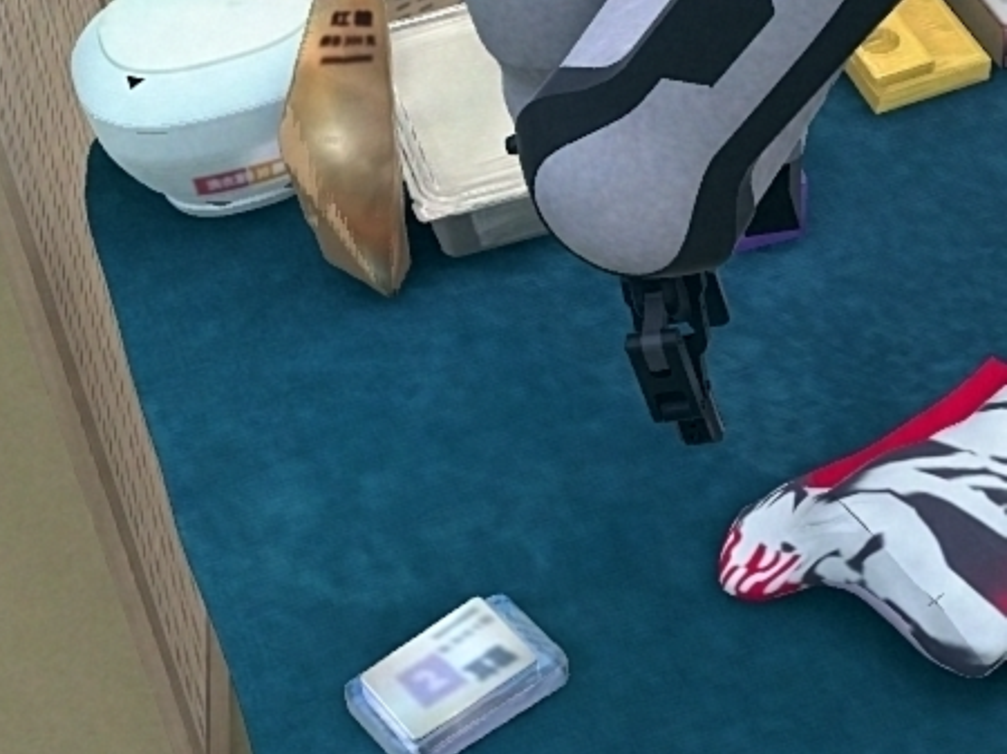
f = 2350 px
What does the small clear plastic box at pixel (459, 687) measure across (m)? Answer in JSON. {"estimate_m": 0.06}
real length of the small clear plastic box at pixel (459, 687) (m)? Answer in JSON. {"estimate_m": 0.10}
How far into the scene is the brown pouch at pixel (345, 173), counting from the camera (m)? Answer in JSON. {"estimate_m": 1.33}
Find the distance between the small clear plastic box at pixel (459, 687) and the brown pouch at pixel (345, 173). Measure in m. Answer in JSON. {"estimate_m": 0.33}
